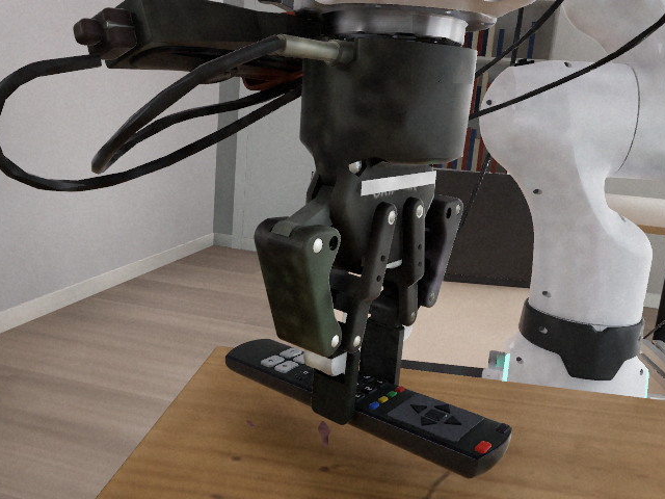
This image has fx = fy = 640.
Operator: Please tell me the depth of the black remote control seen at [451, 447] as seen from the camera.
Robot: 10.8 inches from the camera.
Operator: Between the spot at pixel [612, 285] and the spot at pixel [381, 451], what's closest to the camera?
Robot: The spot at pixel [381, 451], it seems.
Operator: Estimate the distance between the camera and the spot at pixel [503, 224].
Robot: The camera is 56.1 inches from the spot at pixel [503, 224].
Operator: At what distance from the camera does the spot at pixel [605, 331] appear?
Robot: It's about 24.8 inches away.
